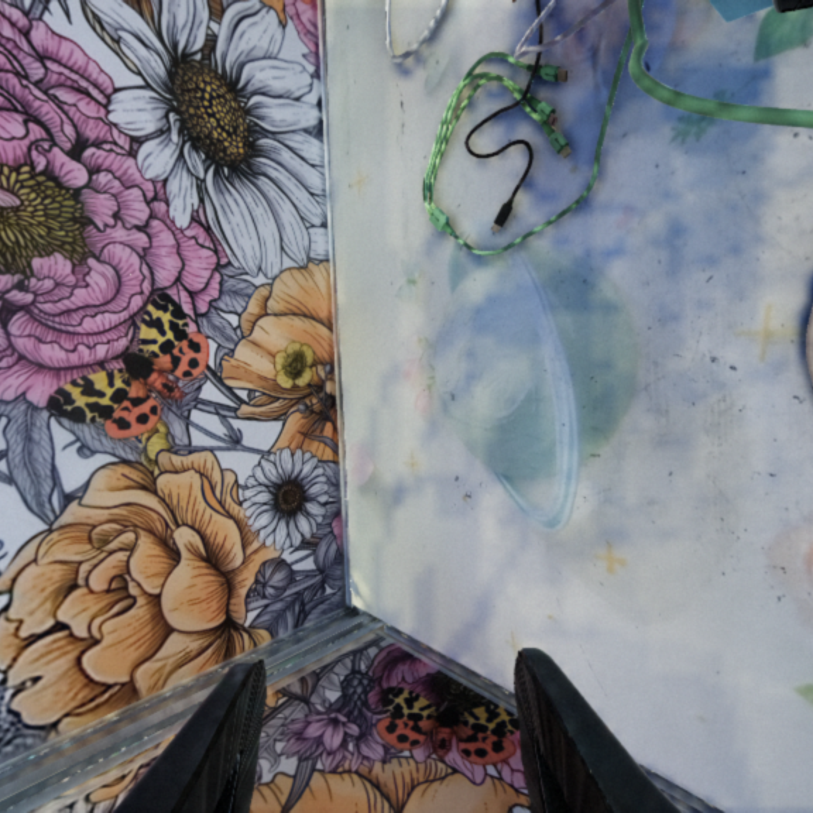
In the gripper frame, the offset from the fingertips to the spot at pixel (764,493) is 224 mm right, 71 mm down and 162 mm forward.
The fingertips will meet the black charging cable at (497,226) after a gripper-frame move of 92 mm right, 74 mm up and 354 mm forward.
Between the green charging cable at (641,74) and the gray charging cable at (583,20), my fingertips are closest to the green charging cable.
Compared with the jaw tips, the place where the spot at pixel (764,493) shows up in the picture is higher.
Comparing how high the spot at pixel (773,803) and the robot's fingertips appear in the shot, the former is lower.
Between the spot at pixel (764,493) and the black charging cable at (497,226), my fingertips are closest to the spot at pixel (764,493).
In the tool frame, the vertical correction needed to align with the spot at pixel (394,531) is 254 mm down.
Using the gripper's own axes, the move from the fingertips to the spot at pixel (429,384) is 38 mm right, 78 mm down and 376 mm forward.
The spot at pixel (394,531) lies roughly 444 mm from the fingertips.
